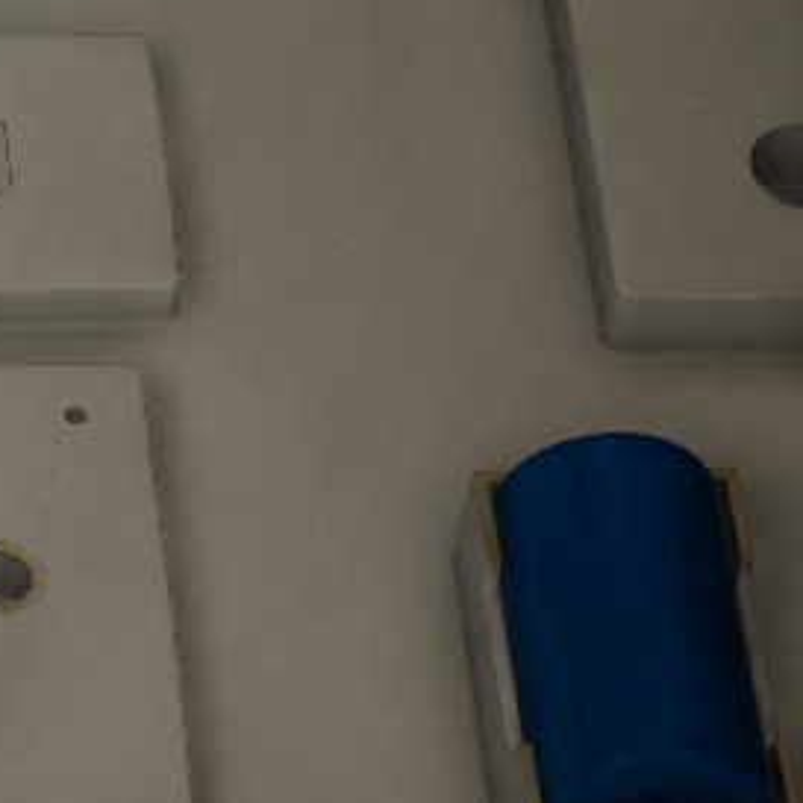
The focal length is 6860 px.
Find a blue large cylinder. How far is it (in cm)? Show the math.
Pixel: (630, 542)
Endpoints: (512, 662), (737, 620)
Size in pixels = sqrt((737 - 512)**2 + (662 - 620)**2) = 229 px
Real size ~ 3.2 cm
Distance from the camera = focal length * real size / size in pixels = 6860 * 3.2 / 229 = 95.9 cm
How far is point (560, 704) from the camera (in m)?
0.95
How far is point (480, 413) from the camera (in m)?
1.02
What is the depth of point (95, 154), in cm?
103.2
